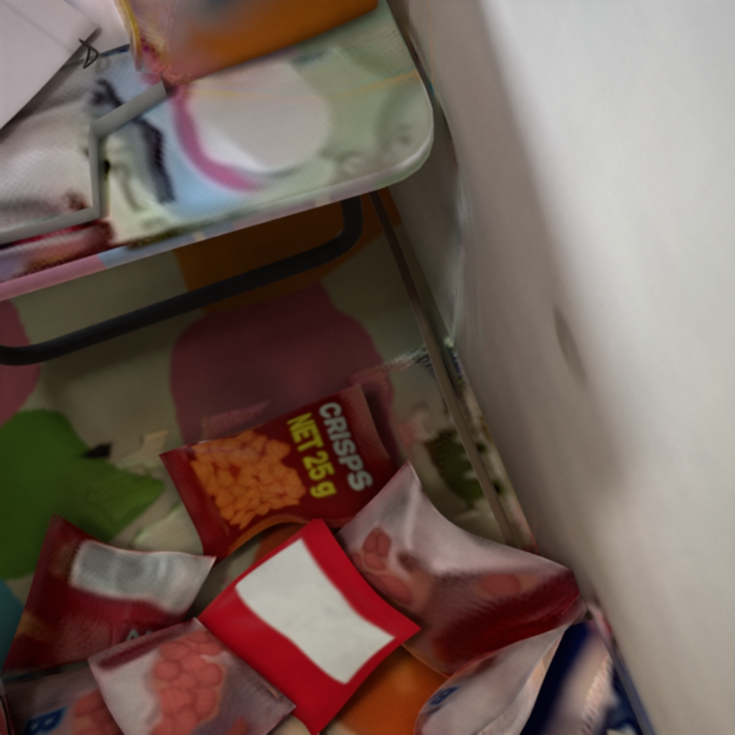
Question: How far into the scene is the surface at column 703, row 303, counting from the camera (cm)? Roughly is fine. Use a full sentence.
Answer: Seen from the camera, the surface at column 703, row 303 lies at a depth of 20 centimeters.

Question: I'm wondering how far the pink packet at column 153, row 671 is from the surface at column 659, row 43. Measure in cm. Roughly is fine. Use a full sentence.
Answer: A string stretched from the surface at column 659, row 43 to the pink packet at column 153, row 671 would measure 36 centimeters.

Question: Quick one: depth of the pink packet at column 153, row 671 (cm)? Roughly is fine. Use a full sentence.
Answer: The range from the camera to the pink packet at column 153, row 671 is 44 centimeters.

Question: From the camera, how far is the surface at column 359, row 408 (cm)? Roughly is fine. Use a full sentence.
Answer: The surface at column 359, row 408 appears at a camera distance of 49 centimeters.

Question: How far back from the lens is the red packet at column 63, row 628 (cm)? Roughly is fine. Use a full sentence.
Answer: The camera is separated from the red packet at column 63, row 628 by 47 centimeters.

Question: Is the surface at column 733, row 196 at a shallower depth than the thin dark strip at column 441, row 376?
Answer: Yes.

